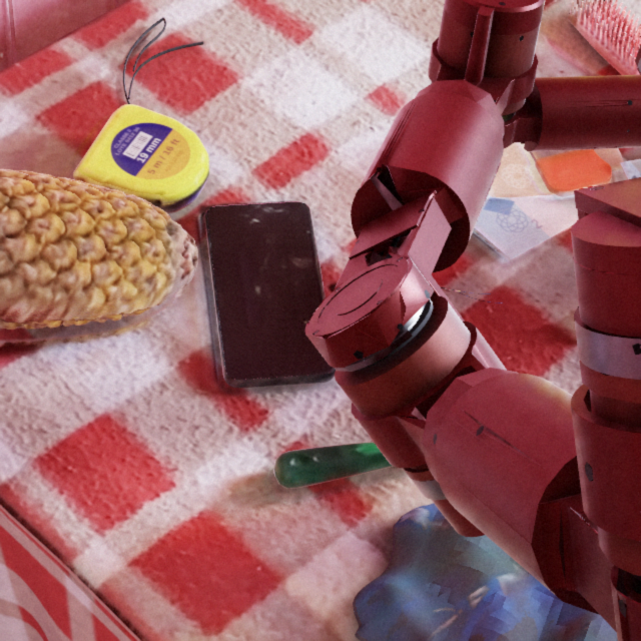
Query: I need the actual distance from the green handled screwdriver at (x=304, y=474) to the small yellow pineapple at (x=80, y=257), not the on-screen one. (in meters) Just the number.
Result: 0.20
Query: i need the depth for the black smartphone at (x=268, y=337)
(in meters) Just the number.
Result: 1.31
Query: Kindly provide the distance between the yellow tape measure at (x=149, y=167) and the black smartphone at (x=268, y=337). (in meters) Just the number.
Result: 0.16
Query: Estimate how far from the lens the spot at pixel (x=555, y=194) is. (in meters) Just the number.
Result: 1.42
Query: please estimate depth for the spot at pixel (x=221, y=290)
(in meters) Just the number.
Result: 1.33
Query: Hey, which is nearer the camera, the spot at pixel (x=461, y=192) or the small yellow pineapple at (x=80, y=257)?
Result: spot at pixel (x=461, y=192)
